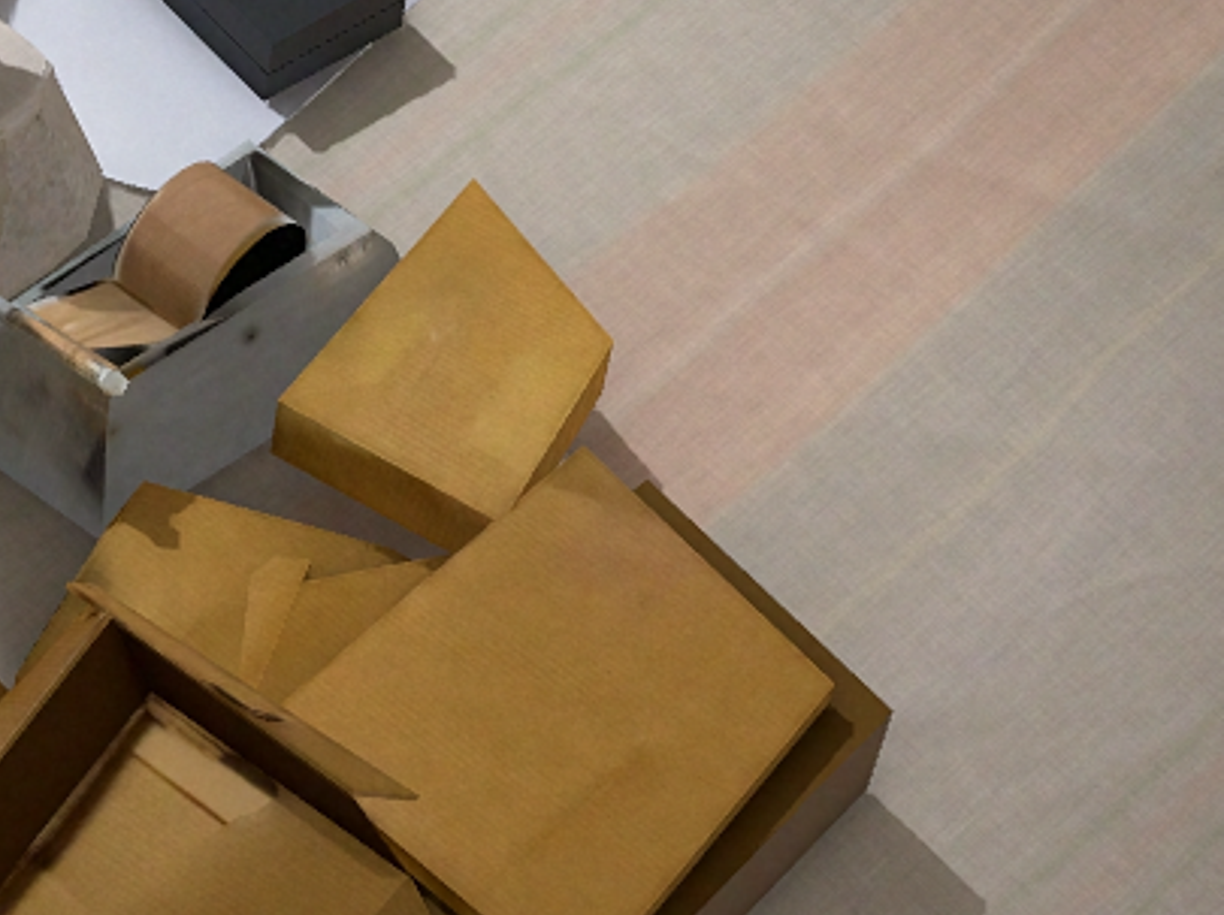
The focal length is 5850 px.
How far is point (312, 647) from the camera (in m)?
2.712
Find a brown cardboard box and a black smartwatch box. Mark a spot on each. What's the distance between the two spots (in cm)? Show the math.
Brown cardboard box: pixel (542, 683), depth ≈ 265.9 cm
Black smartwatch box: pixel (364, 28), depth ≈ 295.4 cm
Gap in the image plane ≈ 33.8 cm
Depth gap = 295.4 - 265.9 = 29.5 cm
Total distance = sqrt(gap in the image plane^2 + depth gap^2) = sqrt(33.8^2 + 29.5^2) = 44.9 cm
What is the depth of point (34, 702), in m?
2.542
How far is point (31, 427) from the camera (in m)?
2.768
